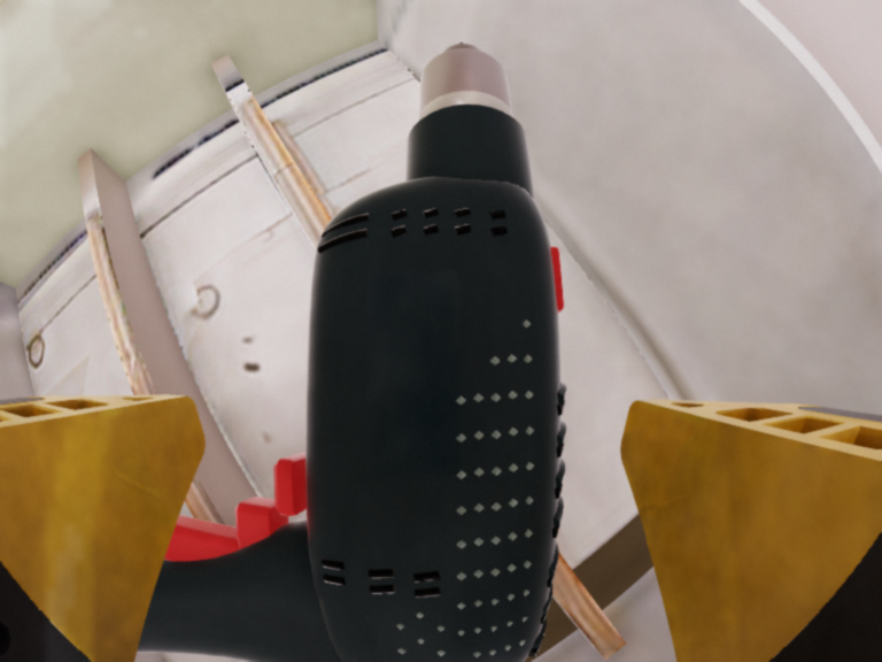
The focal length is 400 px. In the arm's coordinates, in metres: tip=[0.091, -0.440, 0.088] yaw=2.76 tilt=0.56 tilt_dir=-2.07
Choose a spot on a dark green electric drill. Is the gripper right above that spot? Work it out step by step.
Dark green electric drill: pixel (396, 370)
Going straight down, the gripper lands at: (400, 429)
Error right in the image ≈ -0.001 m
Error up in the image ≈ 0.014 m
Image right, in the arm's axes = (cos(yaw), sin(yaw)) = (cos(2.76), sin(2.76)) = (-0.928, 0.372)
Image up, in the arm's axes = (-sin(yaw), cos(yaw)) = (-0.372, -0.928)
Move = error right · image right + error up · image up = -0.001 · (-0.928, 0.372) + 0.014 · (-0.372, -0.928) = (-0.004, -0.013) m
Target = tip + move = (0.091, -0.440) + (-0.004, -0.013) = (0.087, -0.453) m
Length of the move = √((-0.004)² + (-0.013)²) = 0.014 m
Lined up (within 0.02 m)? 0.014 < 0.02, so yes
